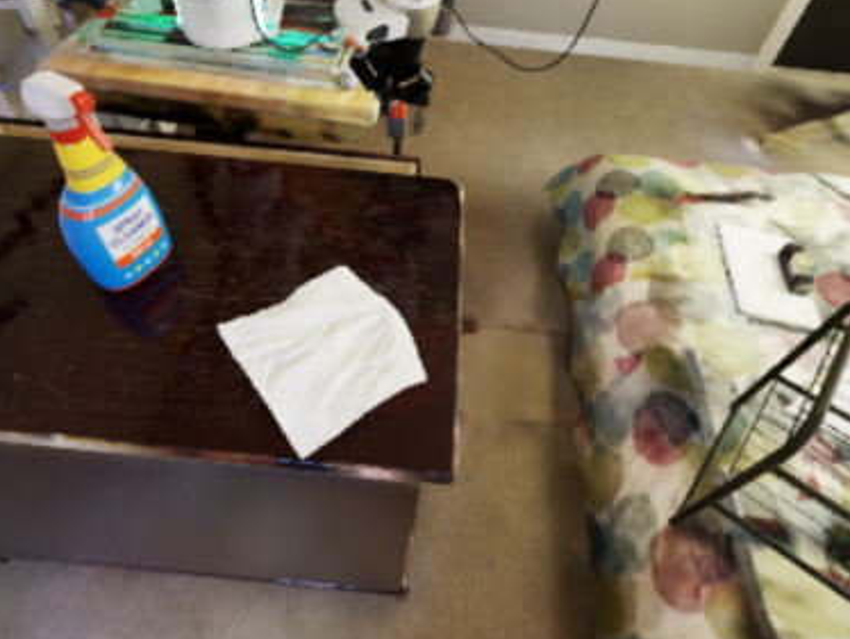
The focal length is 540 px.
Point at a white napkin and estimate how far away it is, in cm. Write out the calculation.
Position in the image: (351, 330)
Endpoints: (259, 393), (394, 307)
Size in the image = √((394 - 259)² + (393 - 307)²) = 160 px
Actual size ≈ 19.6 cm
Distance from the camera = focal length × actual size / size in the image = 540 × 19.6 / 160 = 66.2 cm
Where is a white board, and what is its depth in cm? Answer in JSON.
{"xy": [748, 260], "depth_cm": 130.4}
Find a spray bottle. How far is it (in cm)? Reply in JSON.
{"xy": [105, 185], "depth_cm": 60.9}
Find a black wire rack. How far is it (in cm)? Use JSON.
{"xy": [842, 355], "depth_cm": 68.1}
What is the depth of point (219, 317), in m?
0.678
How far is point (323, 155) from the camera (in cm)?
97.7
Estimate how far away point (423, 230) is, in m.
0.797
